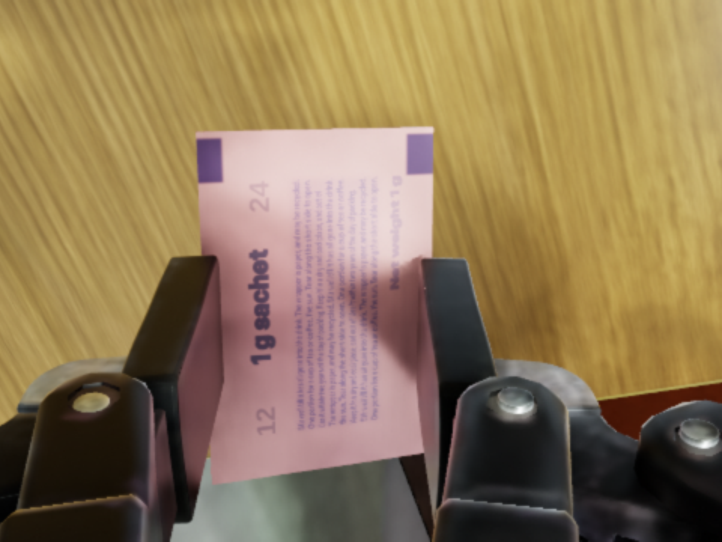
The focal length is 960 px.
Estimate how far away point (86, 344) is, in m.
0.349
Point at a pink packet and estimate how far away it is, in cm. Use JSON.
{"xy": [286, 285], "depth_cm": 14.5}
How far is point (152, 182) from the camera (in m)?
0.308
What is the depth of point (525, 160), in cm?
28.7
